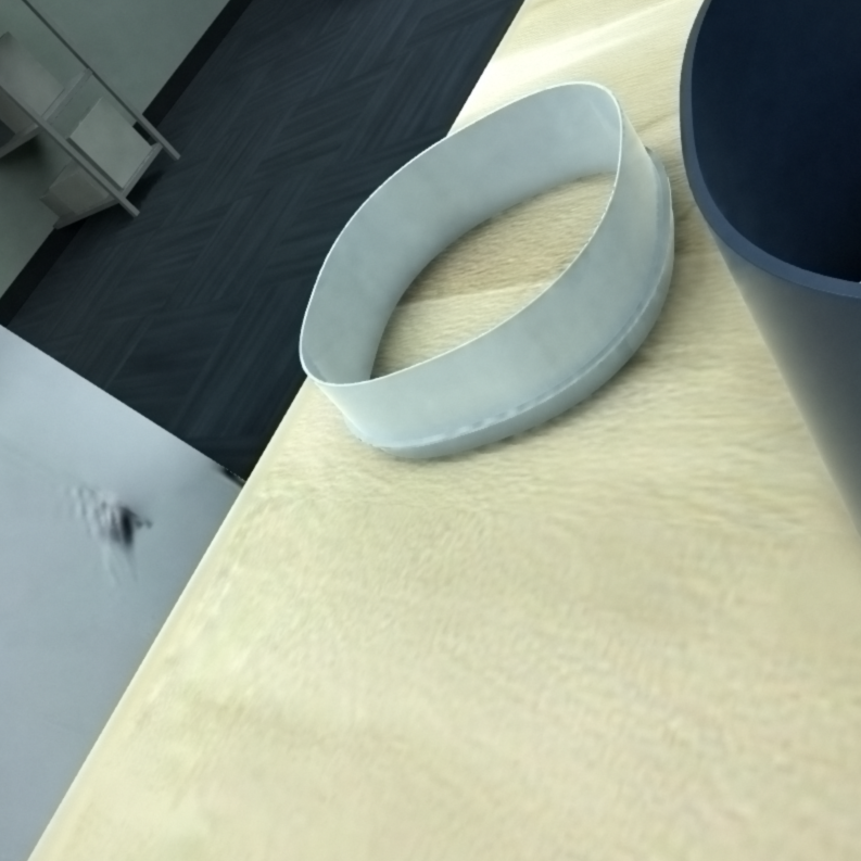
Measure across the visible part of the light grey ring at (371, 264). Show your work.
True span ≈ 13.1 cm
Edge pixels: (328, 397), (662, 164)
Span in the image = sqrt((662 - 328)^2 + (397 - 164)^2) = 407 px
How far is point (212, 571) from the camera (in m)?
0.325
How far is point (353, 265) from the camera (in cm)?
33.6
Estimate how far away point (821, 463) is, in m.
0.200
